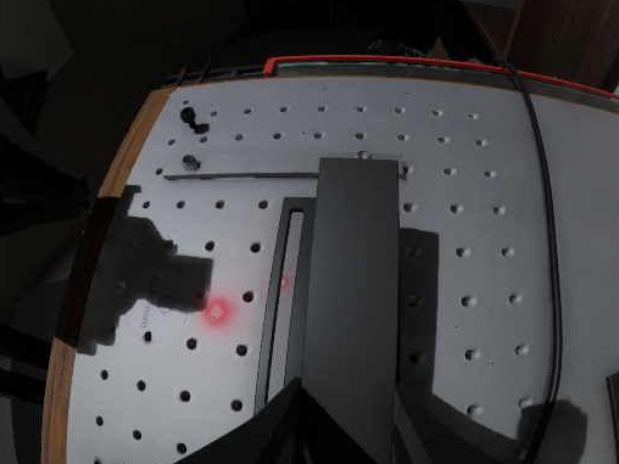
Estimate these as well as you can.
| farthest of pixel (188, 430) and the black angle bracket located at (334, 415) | pixel (188, 430) |
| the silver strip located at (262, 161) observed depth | 180 mm |
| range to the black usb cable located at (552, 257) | 131 mm |
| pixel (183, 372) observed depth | 134 mm |
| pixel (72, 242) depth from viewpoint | 1172 mm |
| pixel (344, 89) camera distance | 211 mm |
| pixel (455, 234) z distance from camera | 151 mm |
